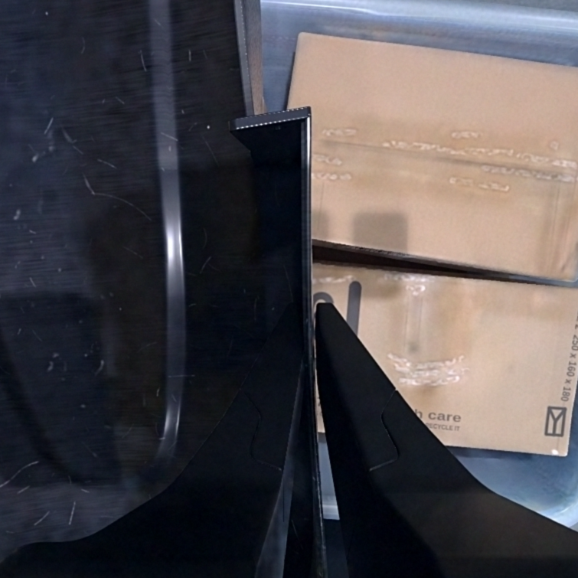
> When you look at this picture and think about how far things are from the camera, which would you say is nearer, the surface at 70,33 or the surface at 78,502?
surface at 70,33
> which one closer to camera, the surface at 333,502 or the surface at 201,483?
surface at 201,483
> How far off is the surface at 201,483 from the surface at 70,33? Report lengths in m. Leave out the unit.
0.122
